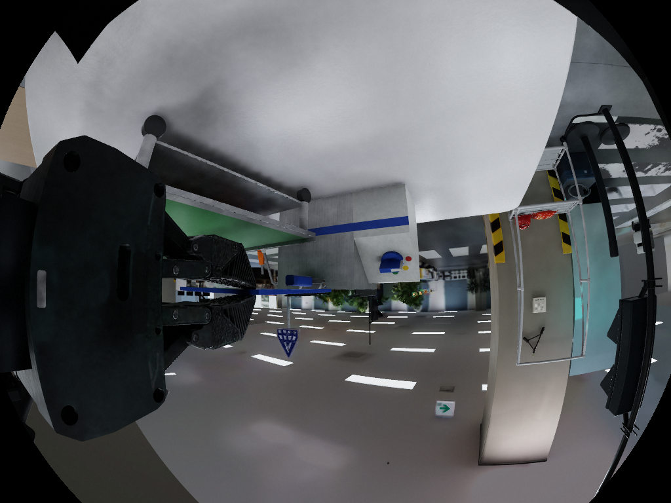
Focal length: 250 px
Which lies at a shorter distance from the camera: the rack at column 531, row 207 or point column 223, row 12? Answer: point column 223, row 12
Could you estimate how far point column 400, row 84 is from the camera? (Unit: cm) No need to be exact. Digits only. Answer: 15
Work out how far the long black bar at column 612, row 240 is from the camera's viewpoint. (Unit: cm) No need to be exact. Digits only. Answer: 82
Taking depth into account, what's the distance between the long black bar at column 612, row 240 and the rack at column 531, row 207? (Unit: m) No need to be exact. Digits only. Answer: 0.65
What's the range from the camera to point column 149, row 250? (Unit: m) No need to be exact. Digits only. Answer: 0.06
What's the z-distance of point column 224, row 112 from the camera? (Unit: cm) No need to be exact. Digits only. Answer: 17
